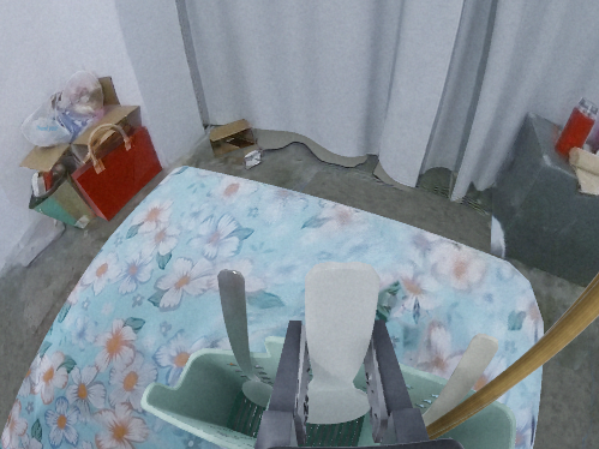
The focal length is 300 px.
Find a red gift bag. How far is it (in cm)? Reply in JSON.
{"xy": [120, 169], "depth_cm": 104.3}
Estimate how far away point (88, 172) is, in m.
0.90
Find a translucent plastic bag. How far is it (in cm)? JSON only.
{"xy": [85, 84], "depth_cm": 83.8}
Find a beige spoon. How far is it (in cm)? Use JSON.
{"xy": [453, 389], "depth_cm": 13.4}
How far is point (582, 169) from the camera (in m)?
0.63
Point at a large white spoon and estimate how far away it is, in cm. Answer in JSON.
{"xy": [335, 288], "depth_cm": 8.0}
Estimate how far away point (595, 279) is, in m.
0.07
